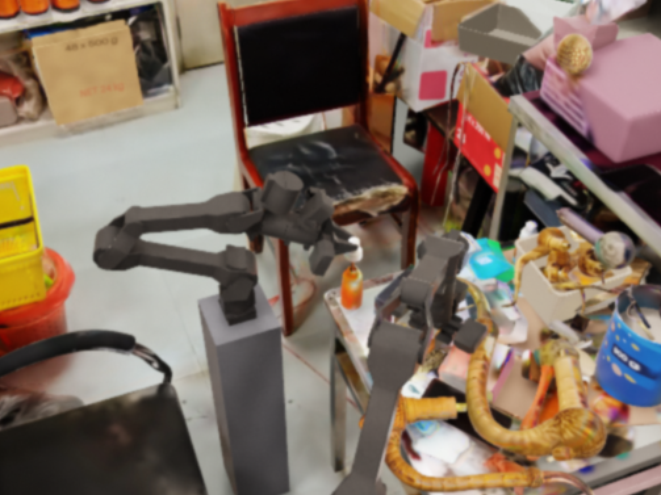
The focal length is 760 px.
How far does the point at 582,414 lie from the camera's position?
4.210 feet

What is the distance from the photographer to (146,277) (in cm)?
260.3

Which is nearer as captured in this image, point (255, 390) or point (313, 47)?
point (255, 390)

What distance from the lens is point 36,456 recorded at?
1576 millimetres

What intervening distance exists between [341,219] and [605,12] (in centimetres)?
87.8

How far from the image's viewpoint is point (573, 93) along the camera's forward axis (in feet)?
5.384

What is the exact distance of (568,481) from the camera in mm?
1256

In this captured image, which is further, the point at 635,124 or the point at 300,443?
the point at 300,443

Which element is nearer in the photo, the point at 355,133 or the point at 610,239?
the point at 610,239

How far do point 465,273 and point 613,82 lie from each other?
0.500 meters

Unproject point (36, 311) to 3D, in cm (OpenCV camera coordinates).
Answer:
(-83.8, 18.3, 212.4)

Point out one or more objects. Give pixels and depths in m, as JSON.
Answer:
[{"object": "purple rectangular container", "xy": [656, 108], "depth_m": 1.526}, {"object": "large yellow brown pipe", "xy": [564, 436], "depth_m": 1.278}, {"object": "orange brown pipe", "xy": [433, 410], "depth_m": 1.340}, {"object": "red wooden chair", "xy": [323, 30], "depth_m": 2.295}]

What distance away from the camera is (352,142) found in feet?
8.001

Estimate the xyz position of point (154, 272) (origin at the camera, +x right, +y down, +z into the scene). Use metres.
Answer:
(-0.615, 0.087, 2.622)

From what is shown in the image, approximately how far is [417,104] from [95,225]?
4.149 feet

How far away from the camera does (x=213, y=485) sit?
2.018 meters

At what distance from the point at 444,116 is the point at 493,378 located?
129.4 cm

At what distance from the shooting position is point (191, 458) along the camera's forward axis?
1582mm
